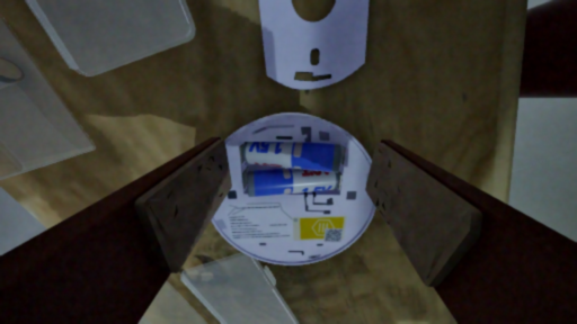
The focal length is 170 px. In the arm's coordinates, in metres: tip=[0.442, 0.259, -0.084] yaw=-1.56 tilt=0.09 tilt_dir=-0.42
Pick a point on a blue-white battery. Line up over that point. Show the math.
Blue-white battery: pixel (264, 180)
Going straight down, the gripper lands at: (297, 158)
Offset right in the image ≈ -0.016 m
Offset up in the image ≈ -0.011 m
Image right, in the arm's axes = (cos(yaw), sin(yaw)) = (cos(-1.56), sin(-1.56)) = (0.011, -1.000)
Image up, in the arm's axes = (-sin(yaw), cos(yaw)) = (1.000, 0.011)
Move = offset right · image right + offset up · image up = -0.016 · (0.011, -1.000) + (-0.011) · (1.000, 0.011) = (-0.011, 0.016) m
New position = tip + move = (0.442, 0.259) + (-0.011, 0.016) = (0.431, 0.275) m
Distance to move = √((-0.011)² + 0.016²) = 0.019 m
Lined up to begin with (within 0.02 m)? 0.019 < 0.02, so yes
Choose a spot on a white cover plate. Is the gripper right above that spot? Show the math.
White cover plate: pixel (344, 51)
Going straight down, the gripper lands at: (297, 158)
Offset right in the image ≈ 0.029 m
Offset up in the image ≈ 0.054 m
Image right, in the arm's axes = (cos(yaw), sin(yaw)) = (cos(-1.56), sin(-1.56)) = (0.011, -1.000)
Image up, in the arm's axes = (-sin(yaw), cos(yaw)) = (1.000, 0.011)
Move = offset right · image right + offset up · image up = 0.029 · (0.011, -1.000) + 0.054 · (1.000, 0.011) = (0.054, -0.028) m
New position = tip + move = (0.442, 0.259) + (0.054, -0.028) = (0.496, 0.231) m
Distance to move = √(0.054² + (-0.028)²) = 0.061 m
Lined up (within 0.02 m)? 0.061 ≥ 0.02, so no
